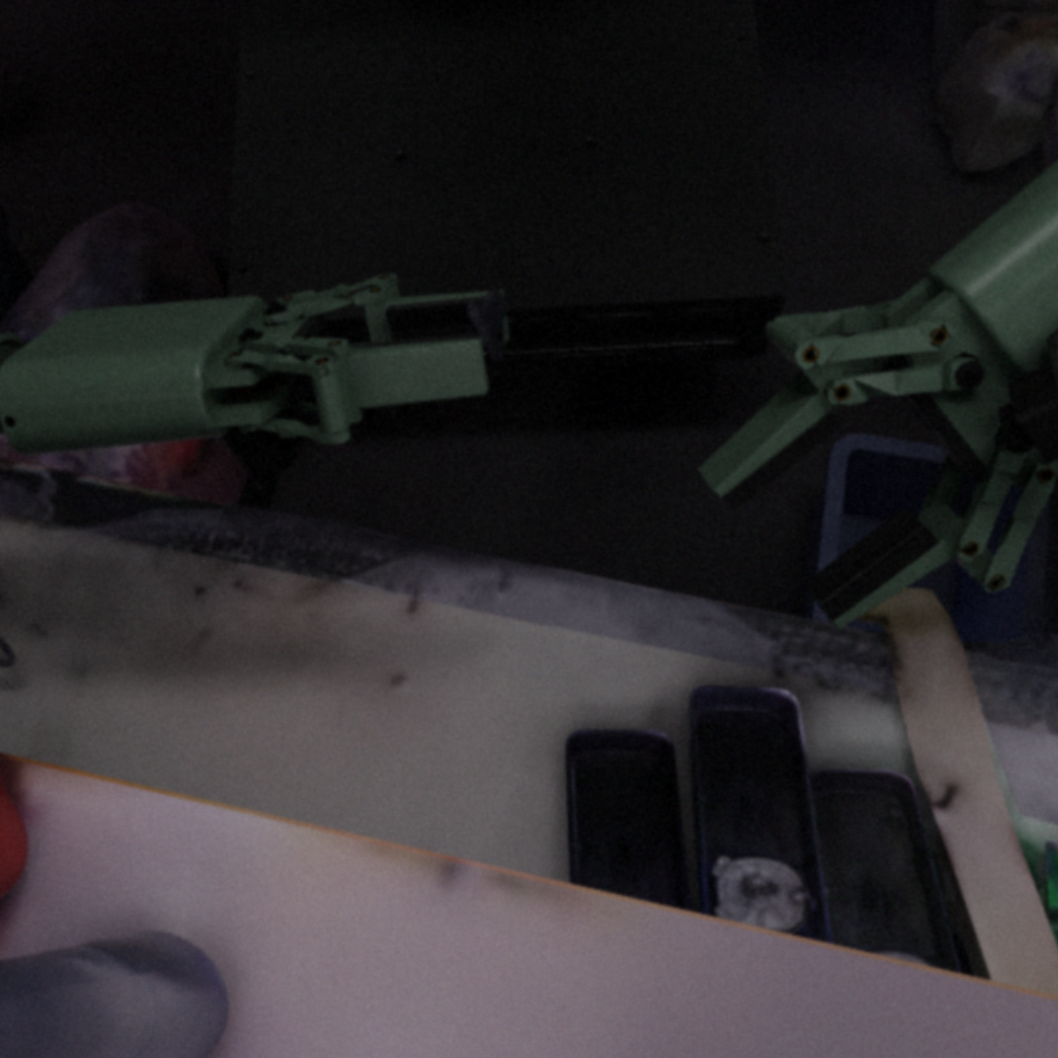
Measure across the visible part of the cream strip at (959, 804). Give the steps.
True span ~ 4.3 cm
Opposite edges: (925, 816), (1000, 791)
Apparent span = sqrt((1000 - 925)**2 + (816 - 791)**2) = 79 px
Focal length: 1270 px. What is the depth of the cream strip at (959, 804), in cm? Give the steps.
Distance = focal length * true span / apparent span = 1270 * 4.3 / 79 = 69.1 cm
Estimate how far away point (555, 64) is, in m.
1.282
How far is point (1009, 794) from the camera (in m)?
0.714
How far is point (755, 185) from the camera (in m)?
1.208
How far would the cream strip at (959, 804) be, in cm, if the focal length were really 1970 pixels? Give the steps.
Distance = focal length * true span / apparent span = 1970 * 4.3 / 79 = 107.2 cm
